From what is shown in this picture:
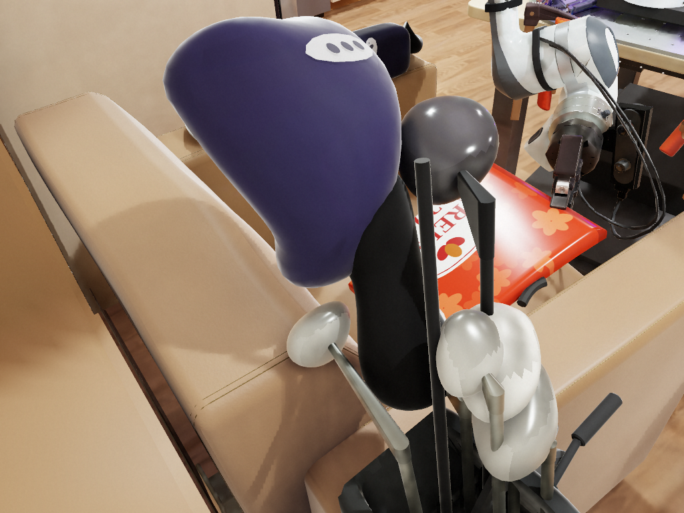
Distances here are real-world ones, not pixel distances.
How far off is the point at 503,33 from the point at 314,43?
63.8 cm

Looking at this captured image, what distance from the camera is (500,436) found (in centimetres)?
39.5

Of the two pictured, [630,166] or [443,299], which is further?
[630,166]

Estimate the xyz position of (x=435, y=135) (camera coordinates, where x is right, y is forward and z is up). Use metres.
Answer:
(0.066, 0.413, 0.085)

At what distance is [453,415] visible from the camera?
0.502 metres

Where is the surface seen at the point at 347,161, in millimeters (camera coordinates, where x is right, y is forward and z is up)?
(3, 370, 60)

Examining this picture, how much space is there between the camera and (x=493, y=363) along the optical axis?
15.28 inches

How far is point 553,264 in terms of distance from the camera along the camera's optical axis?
0.734 m

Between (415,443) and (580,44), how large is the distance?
2.163 ft

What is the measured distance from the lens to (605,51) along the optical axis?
862 mm

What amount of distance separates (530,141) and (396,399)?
638 millimetres

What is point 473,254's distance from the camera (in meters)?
0.775

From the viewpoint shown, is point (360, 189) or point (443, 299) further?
point (443, 299)

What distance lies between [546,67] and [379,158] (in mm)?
634

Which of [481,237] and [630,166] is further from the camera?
[630,166]

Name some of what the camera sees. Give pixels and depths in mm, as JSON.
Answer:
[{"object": "iron club", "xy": [461, 367], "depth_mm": 385}, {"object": "thin black rod", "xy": [442, 471], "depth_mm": 456}, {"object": "club headcover", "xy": [234, 77], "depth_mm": 358}]

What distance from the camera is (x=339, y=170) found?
1.211 ft

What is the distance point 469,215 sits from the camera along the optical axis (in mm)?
395
